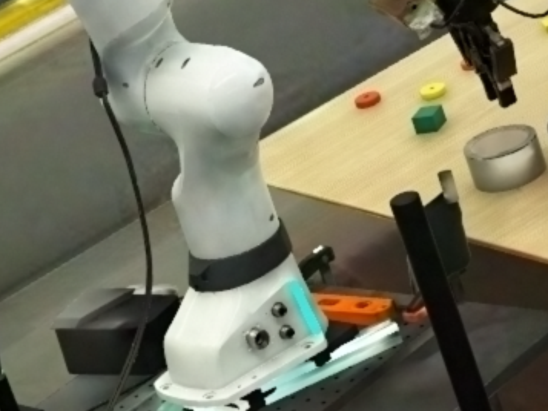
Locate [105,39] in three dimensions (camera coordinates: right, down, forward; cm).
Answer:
(-18.9, -18.7, 303.8)

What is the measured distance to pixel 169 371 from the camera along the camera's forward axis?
3198 millimetres

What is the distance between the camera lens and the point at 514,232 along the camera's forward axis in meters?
3.245

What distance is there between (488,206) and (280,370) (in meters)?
0.371

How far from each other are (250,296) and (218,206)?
11.5 centimetres

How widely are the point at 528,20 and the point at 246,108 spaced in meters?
0.966

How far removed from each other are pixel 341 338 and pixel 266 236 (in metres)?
0.154

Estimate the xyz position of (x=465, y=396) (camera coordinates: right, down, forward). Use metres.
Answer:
(0.212, 0.211, 3.011)

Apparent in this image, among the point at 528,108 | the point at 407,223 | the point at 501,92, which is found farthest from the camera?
the point at 528,108

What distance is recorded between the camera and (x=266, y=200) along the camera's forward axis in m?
3.157

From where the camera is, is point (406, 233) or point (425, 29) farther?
point (425, 29)

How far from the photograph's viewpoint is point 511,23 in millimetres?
3904

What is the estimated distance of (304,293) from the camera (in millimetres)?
3184

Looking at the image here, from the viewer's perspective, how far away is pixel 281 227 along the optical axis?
318.0cm

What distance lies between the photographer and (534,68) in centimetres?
371.4

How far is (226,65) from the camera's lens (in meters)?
3.023

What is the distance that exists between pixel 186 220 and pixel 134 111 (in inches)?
5.59

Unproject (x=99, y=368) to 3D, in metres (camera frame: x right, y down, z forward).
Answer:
(-0.221, 0.207, 3.426)

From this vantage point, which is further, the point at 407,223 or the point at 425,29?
the point at 425,29

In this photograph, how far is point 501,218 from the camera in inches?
129.72

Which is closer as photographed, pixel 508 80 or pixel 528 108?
pixel 508 80

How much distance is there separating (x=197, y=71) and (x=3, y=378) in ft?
1.757

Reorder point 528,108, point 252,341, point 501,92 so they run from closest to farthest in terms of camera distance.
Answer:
point 252,341
point 501,92
point 528,108
